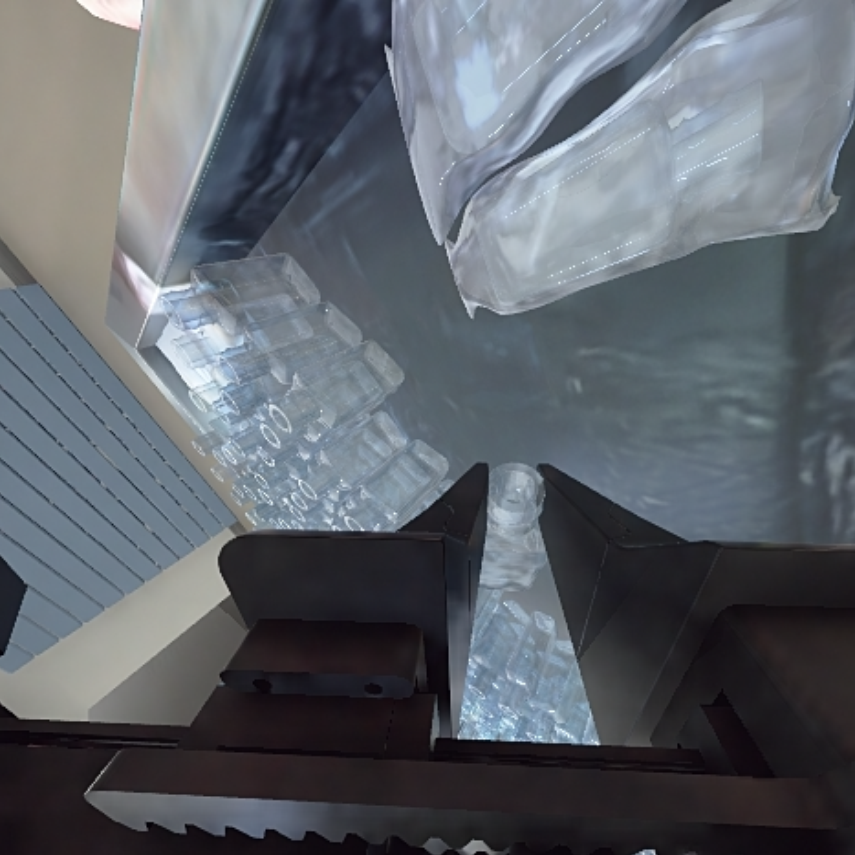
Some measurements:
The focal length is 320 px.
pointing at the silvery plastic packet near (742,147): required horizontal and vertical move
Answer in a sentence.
Move 5.3 centimetres to the right and 8.8 centimetres up to align with the silvery plastic packet near (742,147).

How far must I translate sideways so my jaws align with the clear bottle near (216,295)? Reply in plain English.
Roughly 15.4 centimetres to the left for the clear bottle near (216,295).

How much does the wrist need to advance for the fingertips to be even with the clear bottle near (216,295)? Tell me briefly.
About 9.6 centimetres along the axis.

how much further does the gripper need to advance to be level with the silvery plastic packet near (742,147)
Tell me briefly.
1.1 centimetres along the approach axis.

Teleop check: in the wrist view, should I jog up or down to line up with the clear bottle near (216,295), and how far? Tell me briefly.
Estimate: 5.6 centimetres up.

